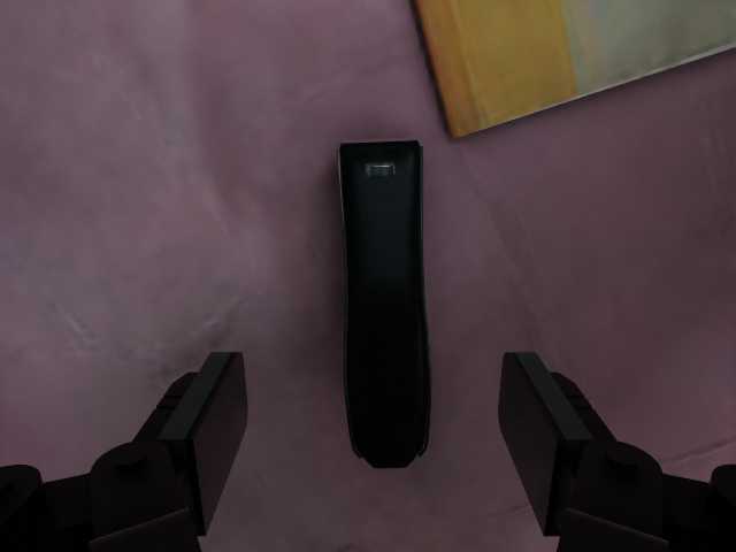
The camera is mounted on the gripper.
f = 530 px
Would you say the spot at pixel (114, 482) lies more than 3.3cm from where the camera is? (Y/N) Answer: Y.
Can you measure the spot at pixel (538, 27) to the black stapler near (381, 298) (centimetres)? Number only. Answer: 11.3
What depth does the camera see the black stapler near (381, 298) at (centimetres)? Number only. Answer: 18.1
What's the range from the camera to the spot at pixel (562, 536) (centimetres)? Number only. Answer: 6.6
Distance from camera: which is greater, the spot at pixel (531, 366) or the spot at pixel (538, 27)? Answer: spot at pixel (538, 27)
